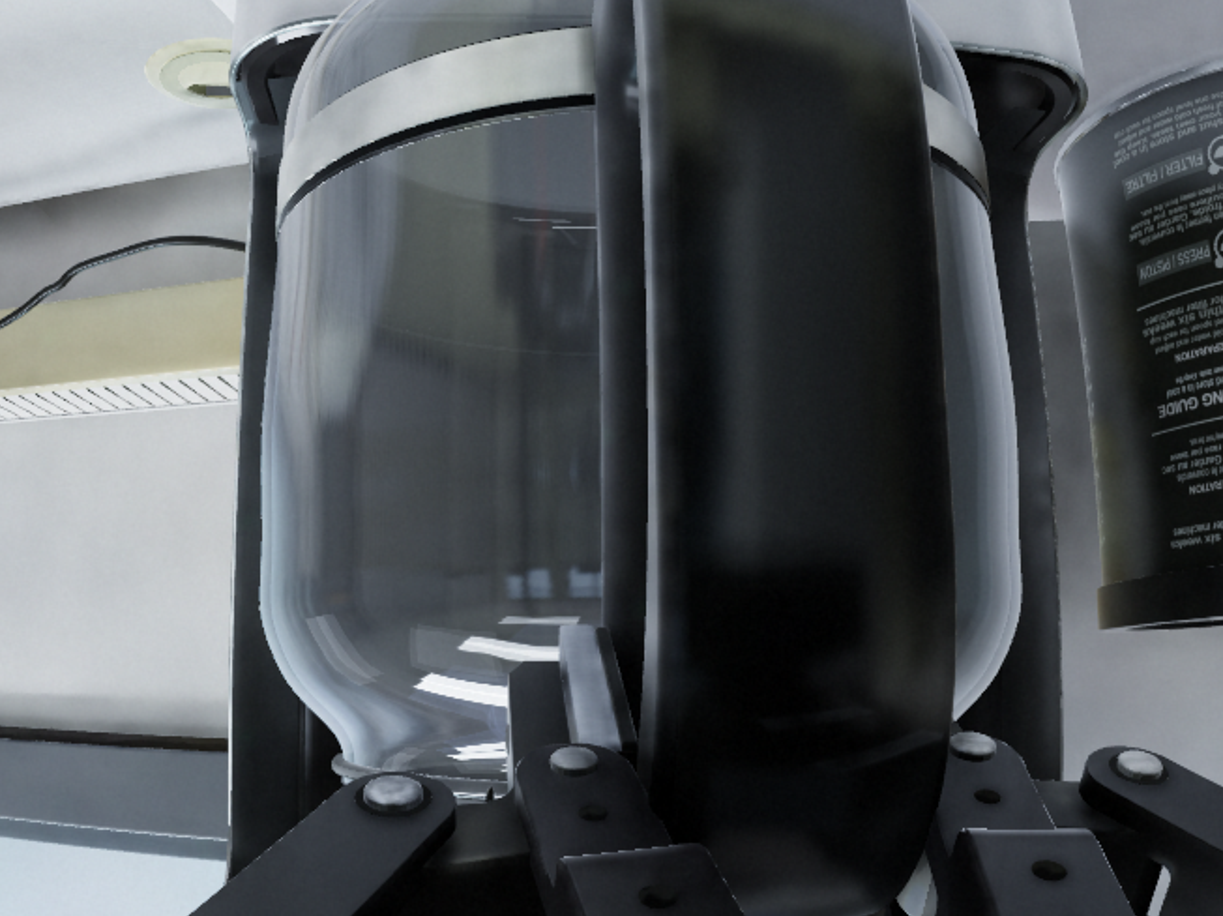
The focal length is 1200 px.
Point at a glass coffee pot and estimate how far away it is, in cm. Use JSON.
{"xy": [643, 356], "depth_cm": 16.5}
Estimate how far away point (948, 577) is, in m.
0.107
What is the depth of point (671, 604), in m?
0.108
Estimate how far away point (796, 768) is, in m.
0.106
